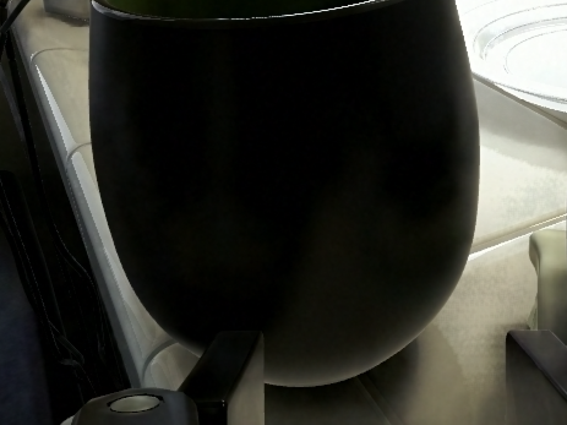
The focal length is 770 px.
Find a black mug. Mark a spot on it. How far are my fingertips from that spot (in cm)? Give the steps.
Where the fingertips would meet: pixel (383, 388), depth ≈ 12.1 cm
Black mug: pixel (245, 92), depth ≈ 15.5 cm
Forward = object depth - fingertip depth = 15.5 - 12.1 = 3.4 cm
Right of the fingertips ≈ -2.7 cm
Down from the fingertips ≈ -5.0 cm
Distance = sqrt(forward^2 + right^2 + down^2) = sqrt(3.4^2 + (-2.7)^2 + (-5.0)^2) = 6.6 cm
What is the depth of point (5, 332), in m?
0.758
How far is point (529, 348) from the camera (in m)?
0.107
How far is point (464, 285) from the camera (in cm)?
25.2
